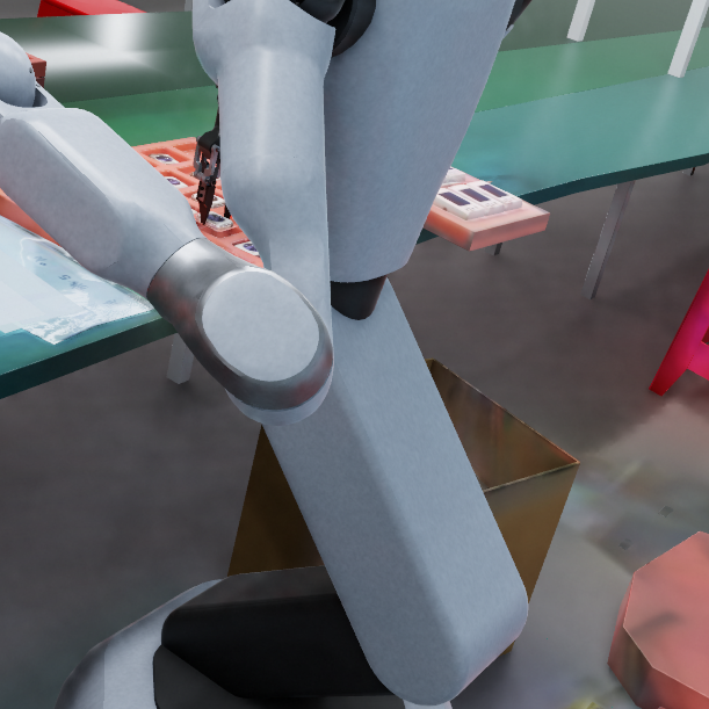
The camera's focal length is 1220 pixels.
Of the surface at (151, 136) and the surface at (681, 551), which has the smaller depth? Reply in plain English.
The surface at (151, 136) is closer to the camera.
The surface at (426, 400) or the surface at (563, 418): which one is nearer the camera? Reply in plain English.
That's the surface at (426, 400).
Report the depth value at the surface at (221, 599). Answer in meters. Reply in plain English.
It's 1.57 m away.
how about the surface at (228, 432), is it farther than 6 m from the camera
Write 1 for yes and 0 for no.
0
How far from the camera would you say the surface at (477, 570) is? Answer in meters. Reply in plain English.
It's roughly 1.38 m from the lens.
